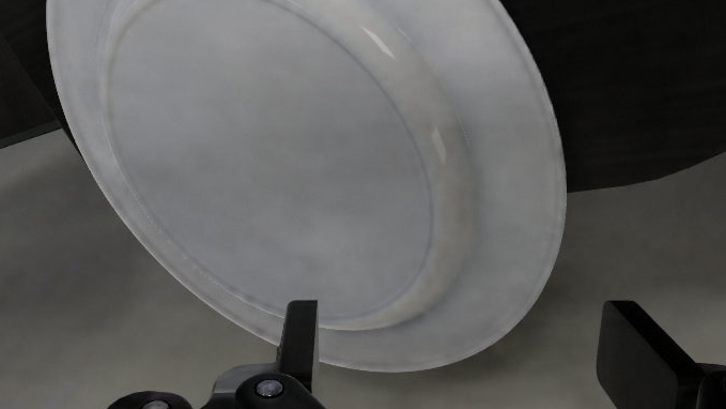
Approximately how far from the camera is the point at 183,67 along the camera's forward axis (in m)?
0.20

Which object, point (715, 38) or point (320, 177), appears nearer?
point (715, 38)

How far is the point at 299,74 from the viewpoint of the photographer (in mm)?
181

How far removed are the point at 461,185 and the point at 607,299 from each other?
148 millimetres

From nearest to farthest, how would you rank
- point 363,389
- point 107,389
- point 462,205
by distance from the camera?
point 462,205, point 363,389, point 107,389

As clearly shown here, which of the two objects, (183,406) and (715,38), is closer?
(183,406)

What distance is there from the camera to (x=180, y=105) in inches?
8.25

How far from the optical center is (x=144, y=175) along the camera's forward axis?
0.24 meters

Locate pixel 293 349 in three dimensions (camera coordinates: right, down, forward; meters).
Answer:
(-0.014, 0.029, 0.133)

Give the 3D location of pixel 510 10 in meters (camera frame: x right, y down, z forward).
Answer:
(0.035, -0.046, 0.158)

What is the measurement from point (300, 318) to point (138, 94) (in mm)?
109

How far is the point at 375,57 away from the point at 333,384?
0.20m

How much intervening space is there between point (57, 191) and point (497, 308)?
3.065 feet

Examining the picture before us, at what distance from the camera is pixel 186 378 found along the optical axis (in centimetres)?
38.8

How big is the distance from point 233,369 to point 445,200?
7.9 cm

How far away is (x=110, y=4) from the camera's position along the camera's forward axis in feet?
0.67

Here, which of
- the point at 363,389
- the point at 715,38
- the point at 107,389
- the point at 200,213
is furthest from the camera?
the point at 107,389

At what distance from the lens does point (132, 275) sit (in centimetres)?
56.6

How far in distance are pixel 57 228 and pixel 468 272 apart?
0.73 metres

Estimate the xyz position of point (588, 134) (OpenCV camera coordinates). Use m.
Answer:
(0.056, -0.017, 0.167)

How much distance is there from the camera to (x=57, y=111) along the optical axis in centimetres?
26.1

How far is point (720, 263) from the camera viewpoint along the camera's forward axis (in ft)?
0.94

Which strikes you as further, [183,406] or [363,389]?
[363,389]
